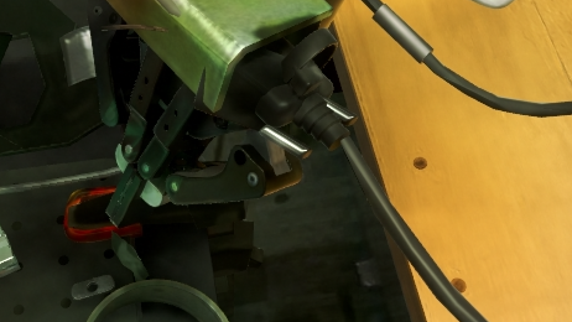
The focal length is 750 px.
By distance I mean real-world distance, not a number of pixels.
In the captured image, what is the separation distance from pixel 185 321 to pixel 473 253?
0.559 feet

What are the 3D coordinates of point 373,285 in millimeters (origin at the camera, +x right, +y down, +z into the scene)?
(155, 221, 1330)

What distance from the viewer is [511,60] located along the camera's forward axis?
0.505 meters

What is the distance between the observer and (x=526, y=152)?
470mm

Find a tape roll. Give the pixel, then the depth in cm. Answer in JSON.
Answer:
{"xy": [119, 300], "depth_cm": 39.3}

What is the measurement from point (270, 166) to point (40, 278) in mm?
186

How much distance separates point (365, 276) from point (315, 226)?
5.19 inches

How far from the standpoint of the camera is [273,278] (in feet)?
4.351

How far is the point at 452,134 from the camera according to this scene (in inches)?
18.64

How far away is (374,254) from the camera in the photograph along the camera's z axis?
1359 millimetres

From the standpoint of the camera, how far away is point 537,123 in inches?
18.95

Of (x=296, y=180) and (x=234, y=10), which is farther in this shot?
(x=296, y=180)

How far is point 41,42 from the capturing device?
0.503m

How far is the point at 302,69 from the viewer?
18.4cm

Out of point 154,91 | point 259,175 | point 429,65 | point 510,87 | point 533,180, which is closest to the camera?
point 429,65

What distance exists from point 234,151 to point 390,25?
80mm

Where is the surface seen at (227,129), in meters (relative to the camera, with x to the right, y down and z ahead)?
(-0.024, -0.013, 0.309)

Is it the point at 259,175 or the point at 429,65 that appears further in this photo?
the point at 259,175
